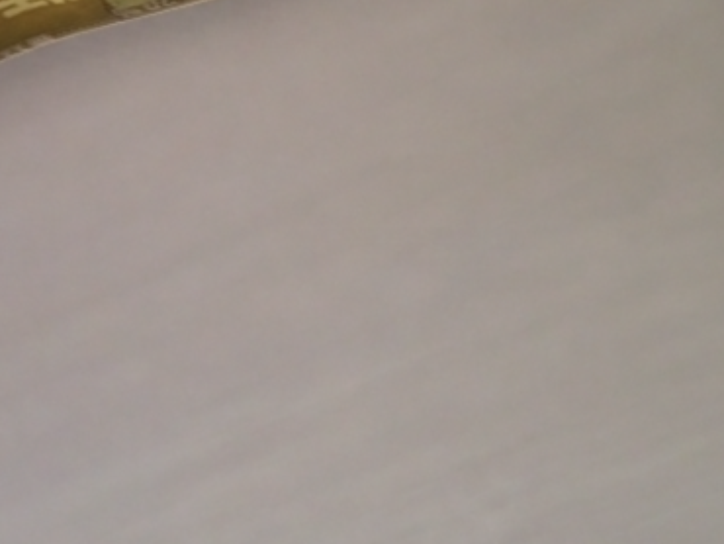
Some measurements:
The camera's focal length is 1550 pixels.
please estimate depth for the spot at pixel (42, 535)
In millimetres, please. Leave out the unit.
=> 394
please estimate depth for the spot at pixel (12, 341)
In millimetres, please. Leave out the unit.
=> 365
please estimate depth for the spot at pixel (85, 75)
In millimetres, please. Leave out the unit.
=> 330
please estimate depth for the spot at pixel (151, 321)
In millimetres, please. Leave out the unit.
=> 360
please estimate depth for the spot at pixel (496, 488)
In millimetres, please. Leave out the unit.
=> 378
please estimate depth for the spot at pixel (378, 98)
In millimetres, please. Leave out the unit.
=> 328
